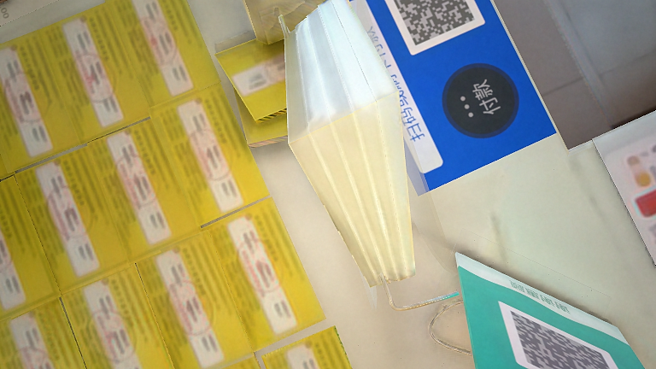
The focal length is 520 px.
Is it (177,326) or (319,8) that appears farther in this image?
(177,326)

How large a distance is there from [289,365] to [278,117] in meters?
0.168

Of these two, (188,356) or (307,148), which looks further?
(188,356)

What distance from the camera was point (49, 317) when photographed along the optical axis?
35.8 cm

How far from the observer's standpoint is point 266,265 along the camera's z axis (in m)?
0.360

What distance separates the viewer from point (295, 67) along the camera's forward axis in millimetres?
249

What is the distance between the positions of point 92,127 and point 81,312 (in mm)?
128

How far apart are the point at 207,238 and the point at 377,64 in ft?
0.647

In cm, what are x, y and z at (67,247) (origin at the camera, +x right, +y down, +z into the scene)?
(-18.0, 4.3, 36.3)

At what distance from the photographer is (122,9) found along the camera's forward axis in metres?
0.380

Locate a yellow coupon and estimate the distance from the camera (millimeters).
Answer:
(141, 170), 368 millimeters

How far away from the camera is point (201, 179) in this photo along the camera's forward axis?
1.201 feet

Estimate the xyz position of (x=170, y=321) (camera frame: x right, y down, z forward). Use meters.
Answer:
(-0.107, 0.093, 0.357)

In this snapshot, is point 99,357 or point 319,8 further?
point 99,357

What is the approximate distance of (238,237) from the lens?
0.362 m

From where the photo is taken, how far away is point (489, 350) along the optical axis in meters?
0.250

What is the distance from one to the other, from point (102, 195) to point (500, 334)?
0.897 feet

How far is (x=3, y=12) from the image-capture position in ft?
1.255
